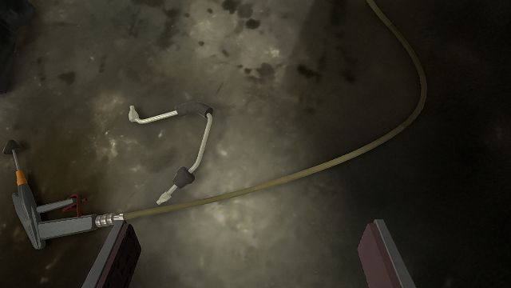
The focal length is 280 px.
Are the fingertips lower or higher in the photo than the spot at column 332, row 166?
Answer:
Lower.
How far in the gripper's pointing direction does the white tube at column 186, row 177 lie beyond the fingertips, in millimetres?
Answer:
277 millimetres.
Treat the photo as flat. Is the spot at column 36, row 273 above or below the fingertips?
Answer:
Below.
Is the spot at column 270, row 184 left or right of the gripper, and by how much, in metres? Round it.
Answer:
0.03 metres to the right.
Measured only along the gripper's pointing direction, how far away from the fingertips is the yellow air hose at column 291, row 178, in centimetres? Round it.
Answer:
30 centimetres.
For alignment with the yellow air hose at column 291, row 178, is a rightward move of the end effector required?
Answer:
Yes.
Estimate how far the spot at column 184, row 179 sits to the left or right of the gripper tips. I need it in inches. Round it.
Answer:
5 inches to the left.
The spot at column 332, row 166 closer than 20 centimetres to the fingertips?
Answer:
No.
